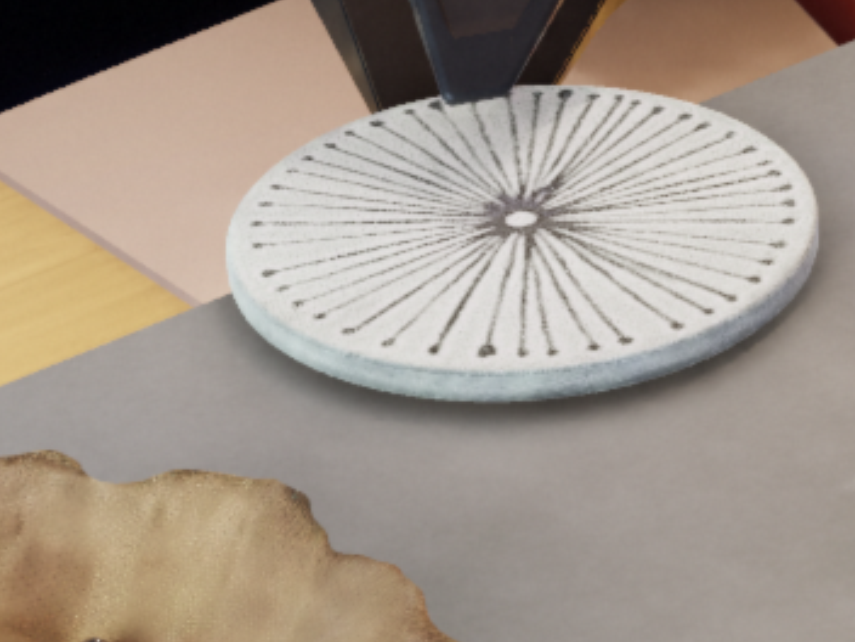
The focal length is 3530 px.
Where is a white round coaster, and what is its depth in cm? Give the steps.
Position in the image: (710, 246)
Opposite edges: (225, 243), (817, 243)
Size in the image = 817 − 225 = 592 px
Actual size ≈ 10.4 cm
Depth = focal length × actual size / size in the image = 3530 × 10.4 / 592 = 62.0 cm
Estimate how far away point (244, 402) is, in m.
0.587
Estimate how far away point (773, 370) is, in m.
0.592
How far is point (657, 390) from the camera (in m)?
0.588
